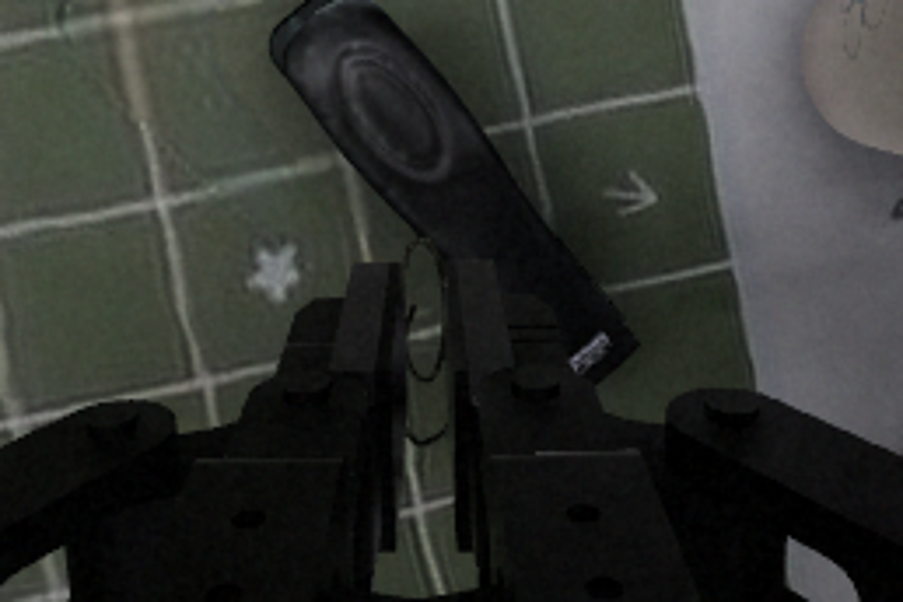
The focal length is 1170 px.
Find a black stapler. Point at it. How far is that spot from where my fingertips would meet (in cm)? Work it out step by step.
Where the fingertips would meet: pixel (425, 349), depth: about 15.5 cm
Black stapler: pixel (439, 176), depth: about 26.2 cm
Ahead = object depth - fingertip depth = 26.2 - 15.5 = 10.7 cm
Right of the fingertips: about 0.4 cm
Down from the fingertips: about -2.3 cm
Distance = sqrt(ahead^2 + right^2 + down^2) = sqrt(10.7^2 + 0.4^2 + (-2.3)^2) = 11.0 cm
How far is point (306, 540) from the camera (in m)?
0.084
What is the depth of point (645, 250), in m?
0.324
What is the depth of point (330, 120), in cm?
25.8
